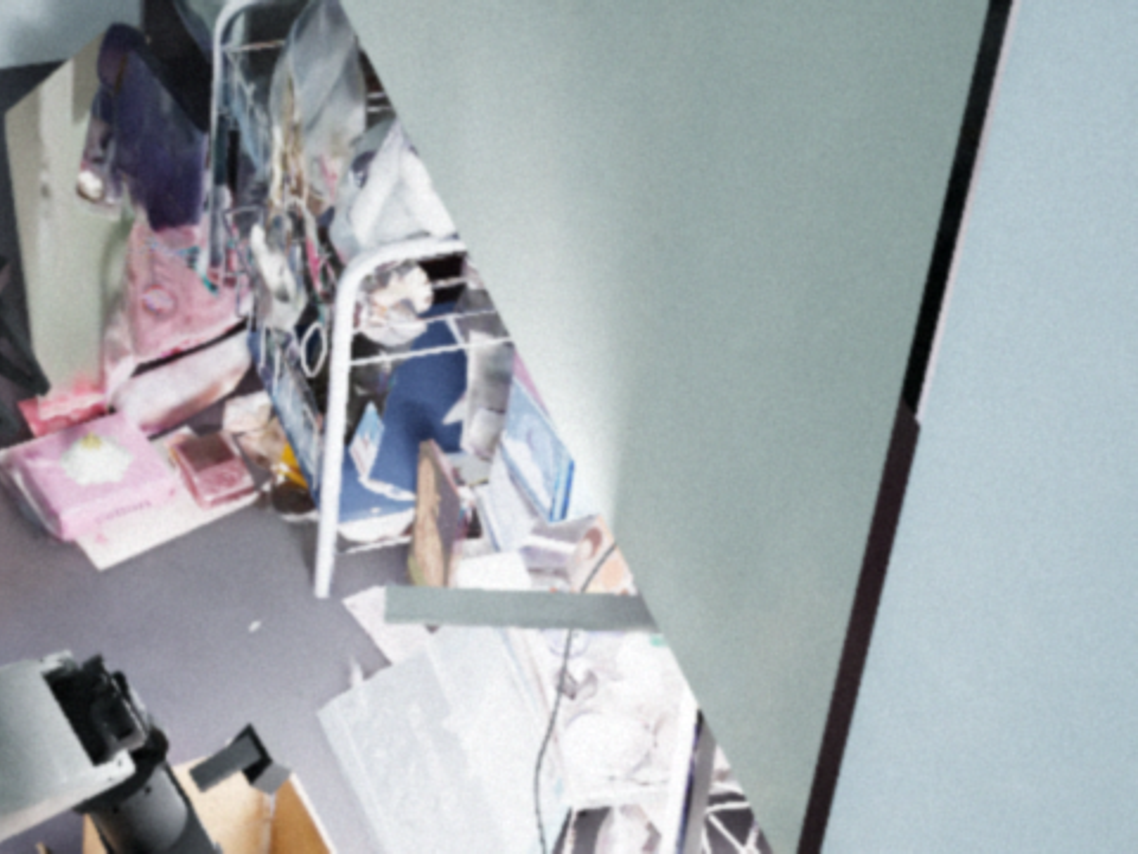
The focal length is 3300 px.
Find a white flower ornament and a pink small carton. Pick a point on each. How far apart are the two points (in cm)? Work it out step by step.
White flower ornament: at (84, 451), depth ≈ 280.4 cm
Pink small carton: at (141, 489), depth ≈ 280.1 cm
Difference across the image ≈ 5.8 cm
Depth difference = 280.4 − 280.1 = 0.3 cm
Straight-line distance = √(difference across the image² + depth difference²) = √(5.8² + 0.3²) = 5.8 cm
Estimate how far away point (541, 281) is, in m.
2.163
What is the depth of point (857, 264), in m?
1.674
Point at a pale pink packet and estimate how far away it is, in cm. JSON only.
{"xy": [193, 383], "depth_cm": 292.9}
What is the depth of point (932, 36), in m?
1.549
